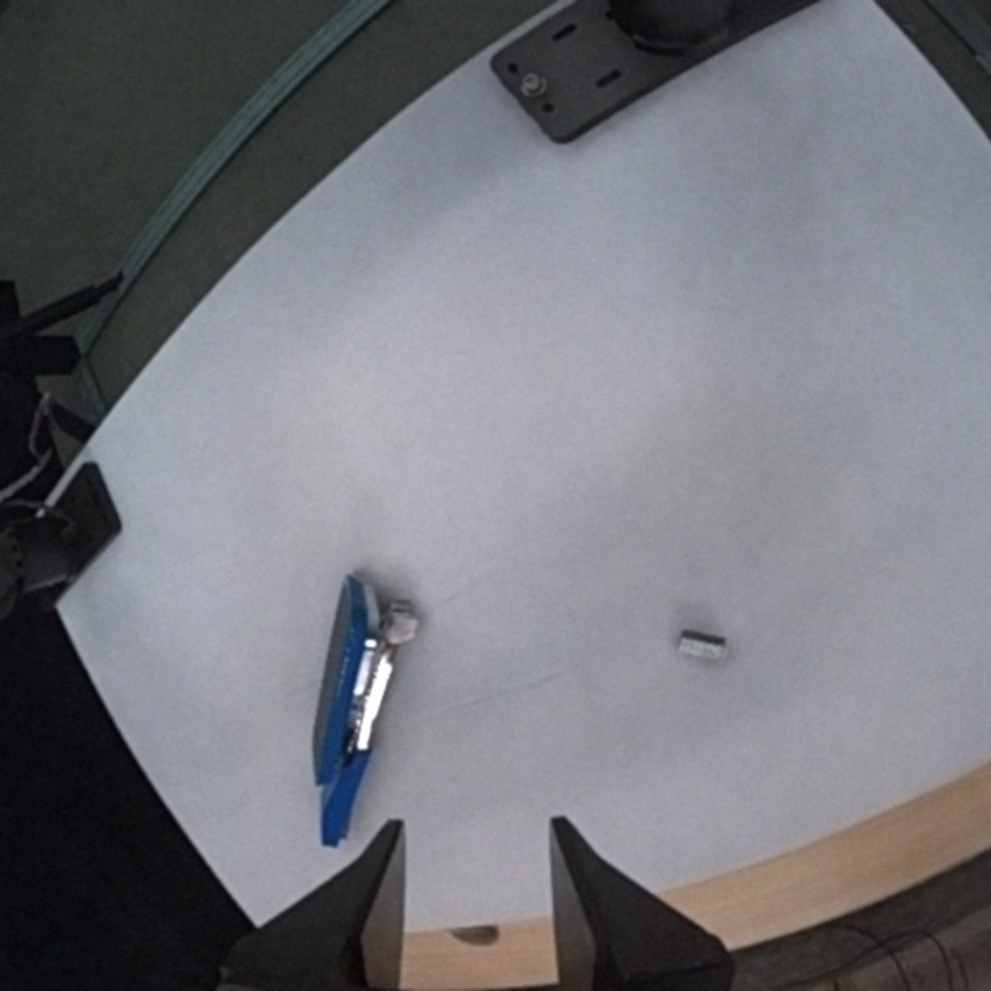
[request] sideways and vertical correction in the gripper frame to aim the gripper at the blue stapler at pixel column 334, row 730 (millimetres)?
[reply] 82 millimetres left, 11 millimetres down
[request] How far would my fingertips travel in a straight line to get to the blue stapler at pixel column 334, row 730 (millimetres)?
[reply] 179 millimetres
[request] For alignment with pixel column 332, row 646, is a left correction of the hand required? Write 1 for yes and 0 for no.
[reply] 1
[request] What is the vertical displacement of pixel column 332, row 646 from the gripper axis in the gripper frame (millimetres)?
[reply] 35 millimetres up
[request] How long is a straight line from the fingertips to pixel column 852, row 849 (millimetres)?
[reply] 300 millimetres
